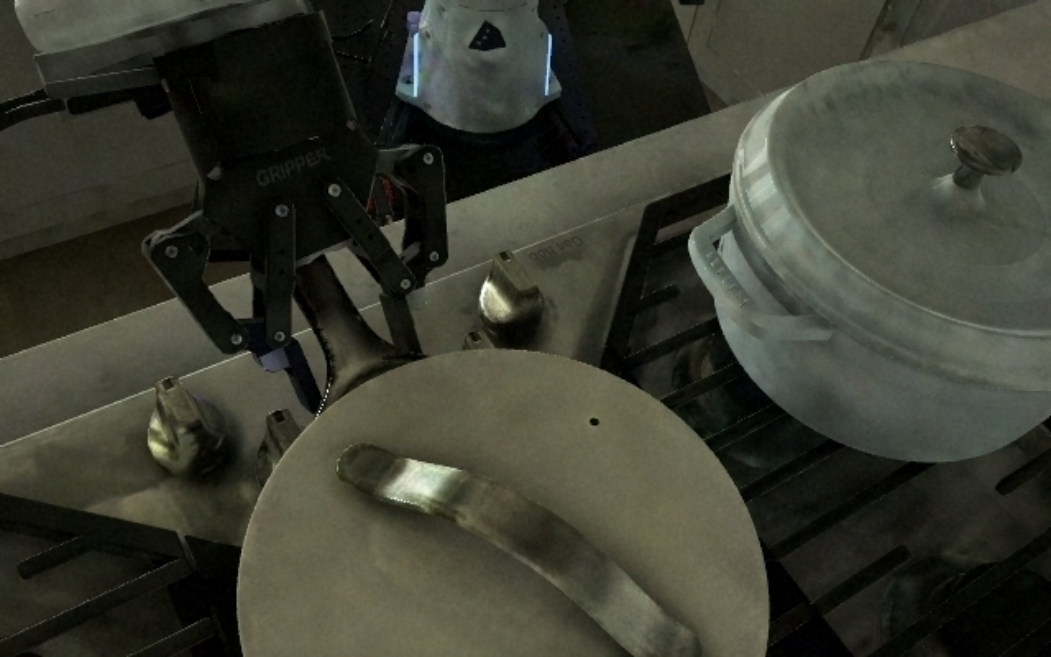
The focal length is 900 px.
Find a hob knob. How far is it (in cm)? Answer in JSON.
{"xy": [518, 314], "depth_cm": 58.6}
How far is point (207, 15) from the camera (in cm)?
35.2
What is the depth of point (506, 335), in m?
0.602
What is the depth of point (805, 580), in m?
0.543
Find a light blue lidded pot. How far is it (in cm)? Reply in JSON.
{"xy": [848, 413], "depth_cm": 49.1}
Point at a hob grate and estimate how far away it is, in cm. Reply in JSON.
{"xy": [191, 611], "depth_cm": 45.9}
